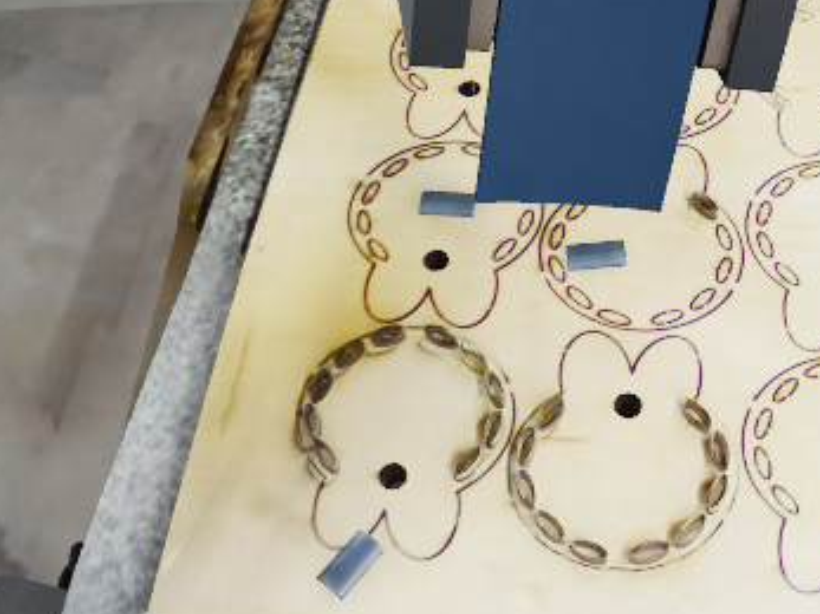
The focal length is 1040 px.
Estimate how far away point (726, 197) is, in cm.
41.8
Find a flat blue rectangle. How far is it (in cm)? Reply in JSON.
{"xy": [643, 1], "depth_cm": 7.4}
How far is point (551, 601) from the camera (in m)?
0.334
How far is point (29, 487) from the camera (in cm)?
152.3
